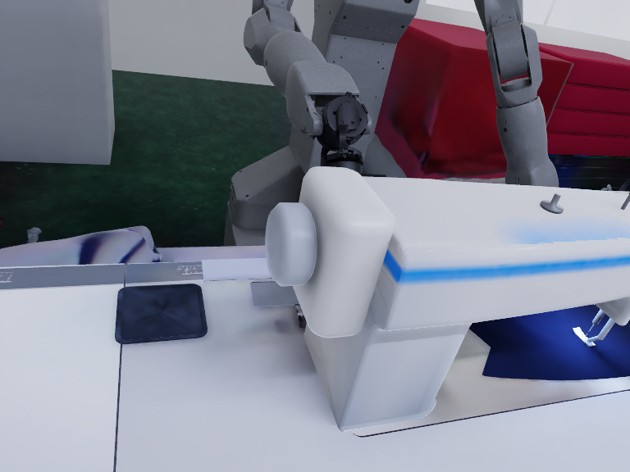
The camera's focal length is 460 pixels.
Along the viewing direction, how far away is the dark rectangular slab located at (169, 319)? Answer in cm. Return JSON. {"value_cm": 54.4}
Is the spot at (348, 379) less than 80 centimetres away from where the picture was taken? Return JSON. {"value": true}
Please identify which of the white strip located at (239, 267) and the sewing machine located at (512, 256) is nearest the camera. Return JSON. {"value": "sewing machine"}
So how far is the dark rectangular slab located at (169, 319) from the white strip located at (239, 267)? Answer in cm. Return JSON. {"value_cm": 13.7}
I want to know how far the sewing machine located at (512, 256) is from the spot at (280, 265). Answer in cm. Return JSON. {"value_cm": 18.9}
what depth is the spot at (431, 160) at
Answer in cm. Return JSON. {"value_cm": 218.9}
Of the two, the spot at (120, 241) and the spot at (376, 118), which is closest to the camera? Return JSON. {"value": "spot at (120, 241)"}
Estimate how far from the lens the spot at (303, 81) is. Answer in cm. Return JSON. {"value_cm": 69.7}
